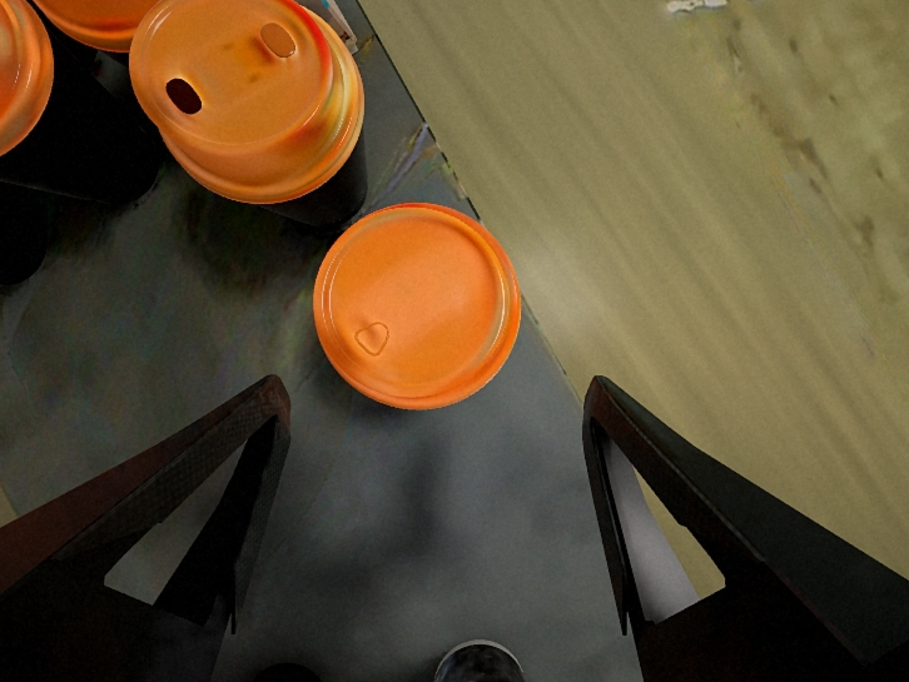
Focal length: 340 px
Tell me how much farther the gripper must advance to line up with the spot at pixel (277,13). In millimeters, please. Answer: 119 millimetres.
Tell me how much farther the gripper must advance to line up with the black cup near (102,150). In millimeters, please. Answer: 137 millimetres.
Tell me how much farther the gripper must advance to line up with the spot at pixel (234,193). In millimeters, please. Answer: 81 millimetres.
